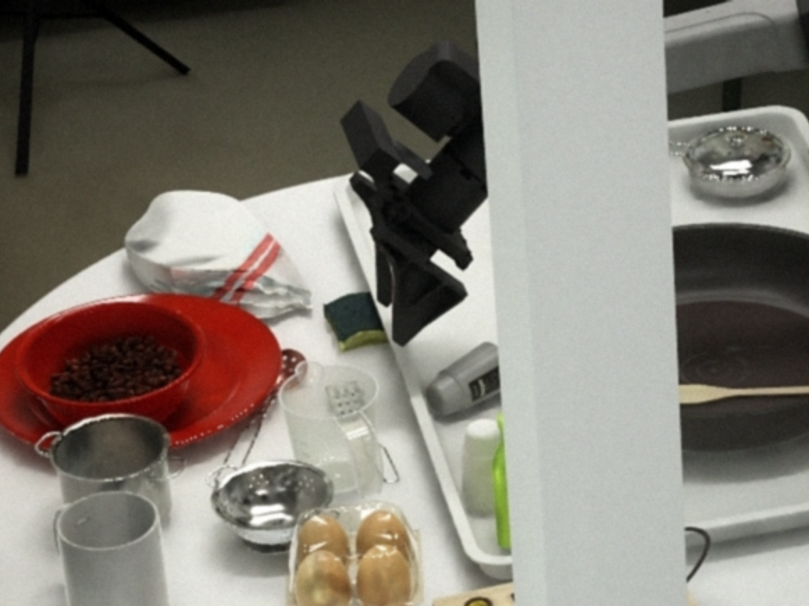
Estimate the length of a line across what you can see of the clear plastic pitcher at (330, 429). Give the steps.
Real size ≈ 7.3 cm
Edge pixels: (287, 432), (376, 427)
Apparent size = √((376 - 287)² + (432 - 427)²) = 89 px
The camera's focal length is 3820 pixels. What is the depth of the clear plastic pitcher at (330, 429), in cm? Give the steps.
Depth = focal length × real size / apparent size = 3820 × 7.3 / 89 = 313.3 cm
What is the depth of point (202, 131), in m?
5.23
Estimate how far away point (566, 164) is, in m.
1.48
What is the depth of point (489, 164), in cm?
157.6
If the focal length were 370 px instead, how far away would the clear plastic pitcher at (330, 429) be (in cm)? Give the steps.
Depth = focal length × real size / apparent size = 370 × 7.3 / 89 = 30.3 cm
